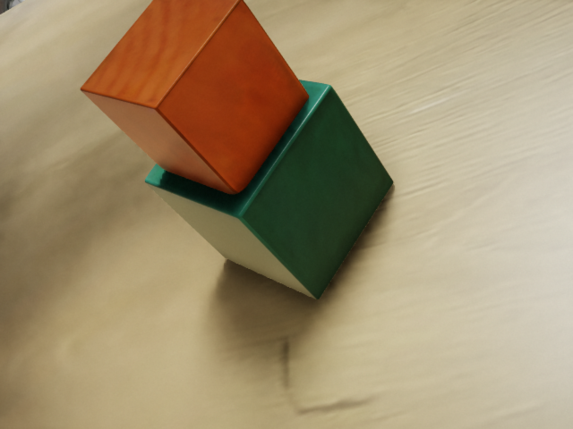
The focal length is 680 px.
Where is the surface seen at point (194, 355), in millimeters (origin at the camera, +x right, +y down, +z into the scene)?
(-32, 49, 240)

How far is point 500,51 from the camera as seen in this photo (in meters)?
0.249

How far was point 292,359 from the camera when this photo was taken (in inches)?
8.58

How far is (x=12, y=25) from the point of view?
1.694 feet

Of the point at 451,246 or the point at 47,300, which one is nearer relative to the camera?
the point at 451,246

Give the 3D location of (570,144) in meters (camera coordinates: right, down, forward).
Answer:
(0.088, -0.022, 0.212)

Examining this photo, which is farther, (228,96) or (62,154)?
(62,154)

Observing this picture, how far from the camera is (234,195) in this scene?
0.197 meters

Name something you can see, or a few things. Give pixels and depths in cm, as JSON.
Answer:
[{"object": "orange block", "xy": [193, 123], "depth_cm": 17.7}, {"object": "green block", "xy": [300, 237], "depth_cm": 21.1}]

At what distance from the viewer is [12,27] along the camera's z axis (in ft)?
1.687

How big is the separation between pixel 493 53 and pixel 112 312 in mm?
178

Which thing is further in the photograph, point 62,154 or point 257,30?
point 62,154

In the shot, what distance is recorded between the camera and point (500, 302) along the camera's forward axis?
0.194m

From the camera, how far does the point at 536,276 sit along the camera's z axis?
0.632 feet

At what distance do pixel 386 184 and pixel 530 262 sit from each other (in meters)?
0.058

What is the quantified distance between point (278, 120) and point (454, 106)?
7.9cm

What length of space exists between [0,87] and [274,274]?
317mm

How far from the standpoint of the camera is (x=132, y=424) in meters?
0.236
